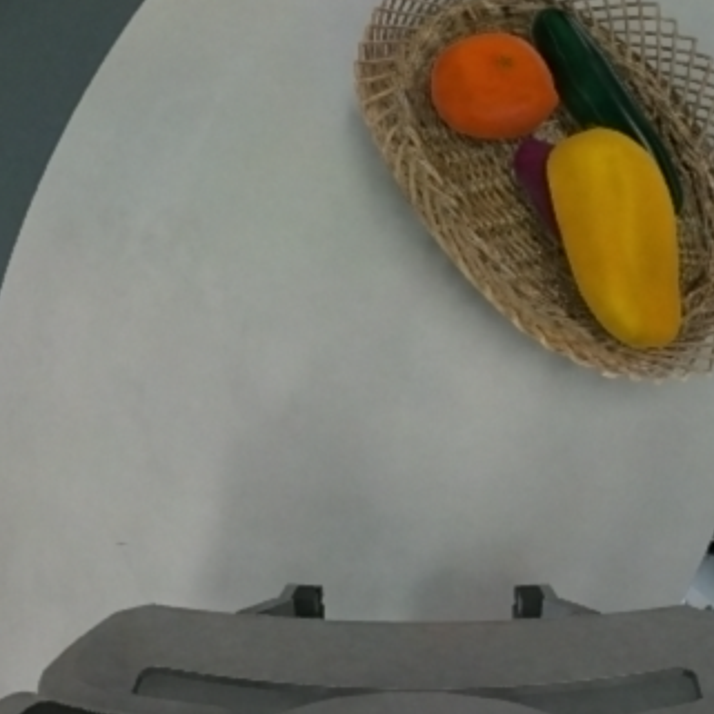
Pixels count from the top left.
**how far away is the orange fruit at pixel (470,92) from the camera in this shot
[A] 0.25 meters [B] 0.13 meters**
[A] 0.25 meters

**How far is the brown wicker basket at pixel (450,185) from me, looking through this camera?
[A] 0.19 meters [B] 0.29 meters**
[B] 0.29 meters

**Is the yellow papaya at pixel (626,259) nearer the camera than the spot at (136,639), or is it the reverse?
[A] the yellow papaya at pixel (626,259) [B] the spot at (136,639)**
[B] the spot at (136,639)

